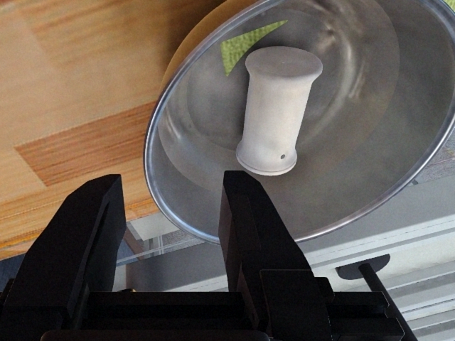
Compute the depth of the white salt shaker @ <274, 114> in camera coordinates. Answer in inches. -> 5.4 inches
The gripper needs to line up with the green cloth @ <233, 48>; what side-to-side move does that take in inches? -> right by 1.0 inches
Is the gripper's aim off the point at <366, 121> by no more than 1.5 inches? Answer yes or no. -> no
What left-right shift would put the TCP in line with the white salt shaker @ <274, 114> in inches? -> right by 1.7 inches
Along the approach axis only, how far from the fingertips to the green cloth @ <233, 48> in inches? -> 2.6 inches
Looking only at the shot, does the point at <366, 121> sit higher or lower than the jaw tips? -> higher
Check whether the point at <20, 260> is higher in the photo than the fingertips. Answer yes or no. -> no
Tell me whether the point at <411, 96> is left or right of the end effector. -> right
